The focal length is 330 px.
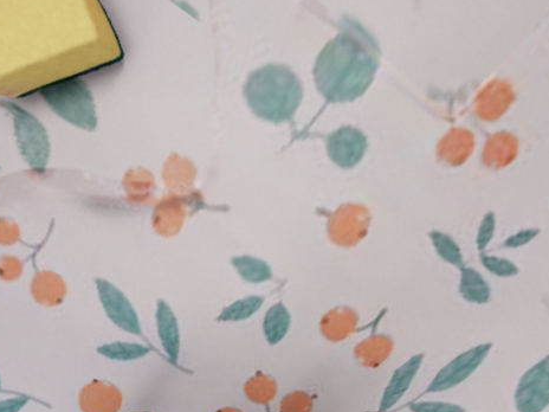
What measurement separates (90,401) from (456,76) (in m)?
0.29

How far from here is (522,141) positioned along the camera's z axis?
0.19 meters

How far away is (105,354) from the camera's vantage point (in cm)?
18.9

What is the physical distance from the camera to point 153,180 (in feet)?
0.58

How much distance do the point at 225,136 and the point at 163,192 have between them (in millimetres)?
46

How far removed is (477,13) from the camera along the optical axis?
0.18 meters

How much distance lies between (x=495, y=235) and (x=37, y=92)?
0.26 meters

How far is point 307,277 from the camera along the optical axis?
0.629ft

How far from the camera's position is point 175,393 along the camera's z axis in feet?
0.64

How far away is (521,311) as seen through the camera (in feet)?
0.67

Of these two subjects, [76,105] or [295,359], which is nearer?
[76,105]

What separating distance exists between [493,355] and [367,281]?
0.321 feet

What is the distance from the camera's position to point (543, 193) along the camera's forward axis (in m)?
0.20

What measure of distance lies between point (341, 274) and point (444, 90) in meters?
0.11

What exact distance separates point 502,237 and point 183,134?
0.19 metres

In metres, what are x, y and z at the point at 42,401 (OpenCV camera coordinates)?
(-0.149, 0.126, 0.190)

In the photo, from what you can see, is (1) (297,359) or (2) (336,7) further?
(1) (297,359)

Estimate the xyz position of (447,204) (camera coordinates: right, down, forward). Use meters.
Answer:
(0.097, 0.000, 0.192)

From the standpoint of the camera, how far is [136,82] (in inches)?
6.72

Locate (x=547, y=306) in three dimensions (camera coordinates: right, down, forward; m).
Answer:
(0.165, 0.062, 0.205)
